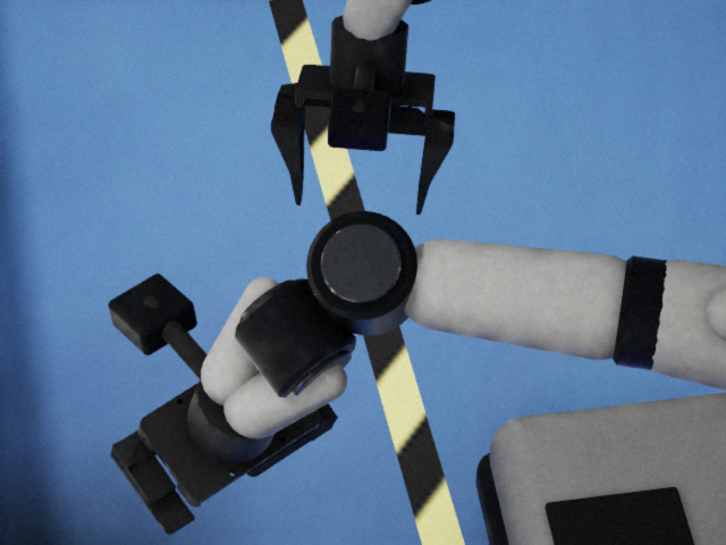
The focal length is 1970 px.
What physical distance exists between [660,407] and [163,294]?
110.4cm

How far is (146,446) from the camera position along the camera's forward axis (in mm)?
1252

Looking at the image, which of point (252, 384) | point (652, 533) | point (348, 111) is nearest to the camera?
point (252, 384)

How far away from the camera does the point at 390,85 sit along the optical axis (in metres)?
1.460

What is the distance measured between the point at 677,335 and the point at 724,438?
1157 millimetres

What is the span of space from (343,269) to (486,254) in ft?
0.270

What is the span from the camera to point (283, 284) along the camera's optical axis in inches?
46.00

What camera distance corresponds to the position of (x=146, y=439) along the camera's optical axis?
4.064ft

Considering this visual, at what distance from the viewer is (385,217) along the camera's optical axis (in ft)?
3.724

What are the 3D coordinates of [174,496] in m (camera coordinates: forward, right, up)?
(1.252, -0.120, -0.142)

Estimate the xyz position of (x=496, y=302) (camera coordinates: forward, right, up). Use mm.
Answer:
(1119, 76, -17)

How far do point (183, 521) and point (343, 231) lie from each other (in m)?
0.239

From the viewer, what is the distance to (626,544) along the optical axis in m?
2.128

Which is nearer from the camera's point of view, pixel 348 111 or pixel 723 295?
pixel 723 295

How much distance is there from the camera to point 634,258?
3.701 ft

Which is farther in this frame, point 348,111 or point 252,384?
point 348,111

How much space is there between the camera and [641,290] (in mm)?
1108

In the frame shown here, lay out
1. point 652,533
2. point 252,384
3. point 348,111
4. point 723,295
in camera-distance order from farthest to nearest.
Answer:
point 652,533
point 348,111
point 252,384
point 723,295

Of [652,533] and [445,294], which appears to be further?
[652,533]

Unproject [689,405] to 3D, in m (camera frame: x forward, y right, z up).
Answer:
(2.256, 0.373, -0.152)

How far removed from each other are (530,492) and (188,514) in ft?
3.216

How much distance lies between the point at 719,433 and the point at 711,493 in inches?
3.26

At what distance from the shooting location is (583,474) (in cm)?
219.3
